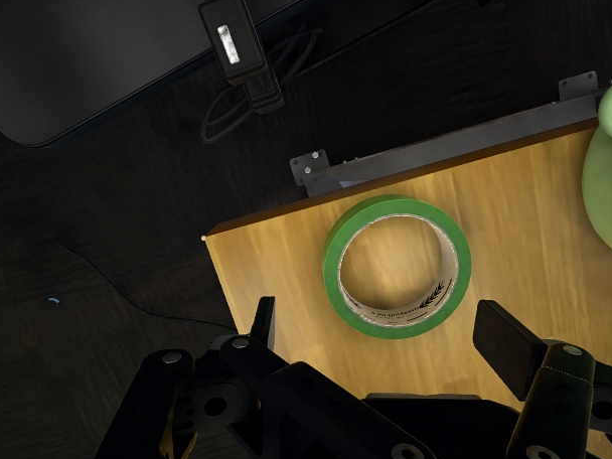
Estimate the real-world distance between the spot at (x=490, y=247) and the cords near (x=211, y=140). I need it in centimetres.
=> 23.4
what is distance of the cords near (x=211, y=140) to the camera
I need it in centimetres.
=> 31.0
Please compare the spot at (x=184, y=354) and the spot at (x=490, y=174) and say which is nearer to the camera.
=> spot at (x=184, y=354)
